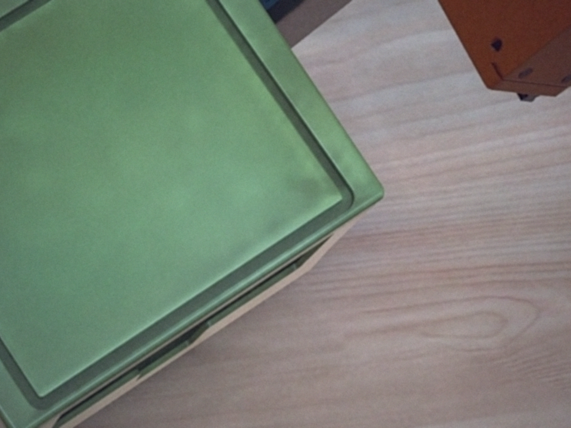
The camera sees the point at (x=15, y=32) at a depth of 82cm.
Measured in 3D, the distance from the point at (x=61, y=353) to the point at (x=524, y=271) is 24cm.
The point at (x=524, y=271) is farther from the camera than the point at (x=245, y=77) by 16cm.
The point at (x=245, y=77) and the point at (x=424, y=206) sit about 18cm from each other.
